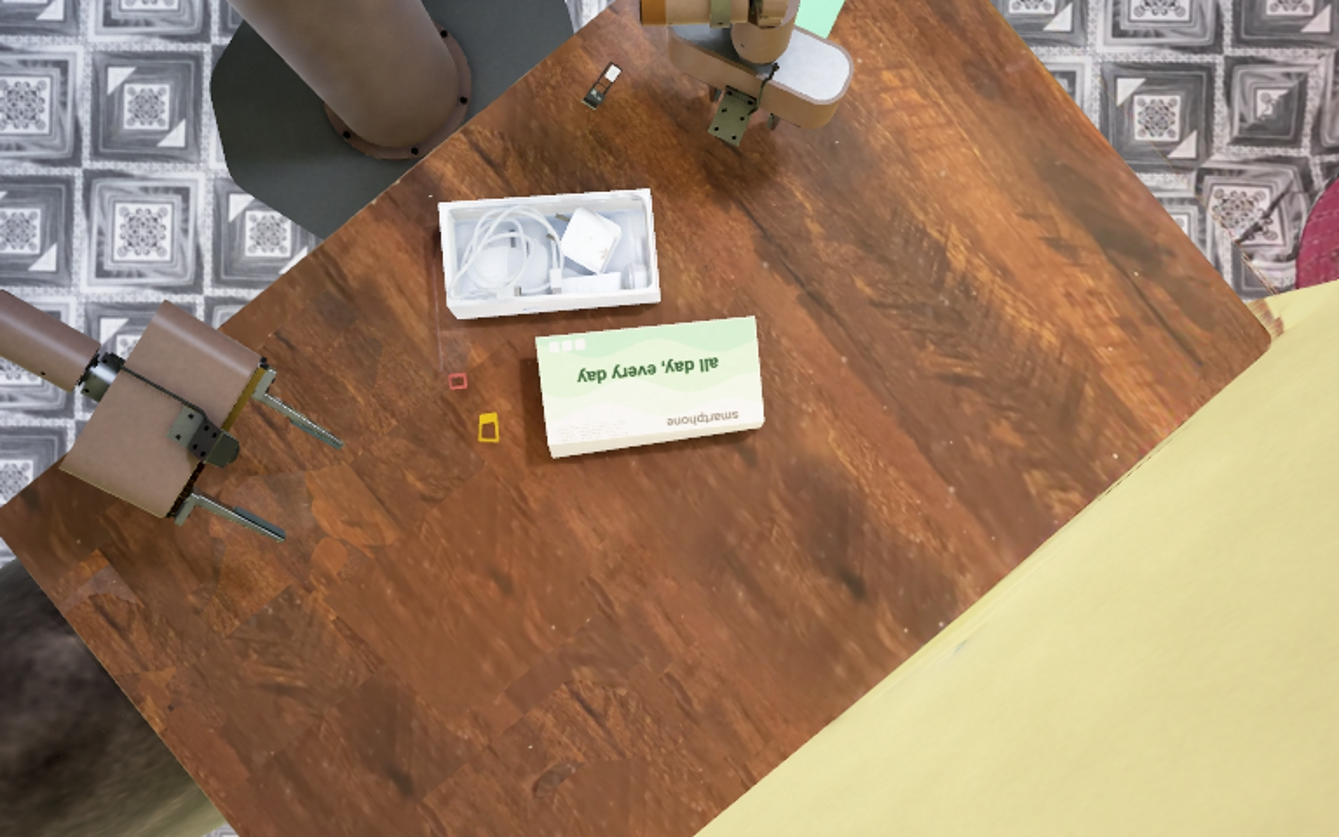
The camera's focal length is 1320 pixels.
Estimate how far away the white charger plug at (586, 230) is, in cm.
116.5
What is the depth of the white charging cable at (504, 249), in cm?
110.2
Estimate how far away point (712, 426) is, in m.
1.121
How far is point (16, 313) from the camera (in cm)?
95.3
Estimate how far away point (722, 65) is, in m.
0.997
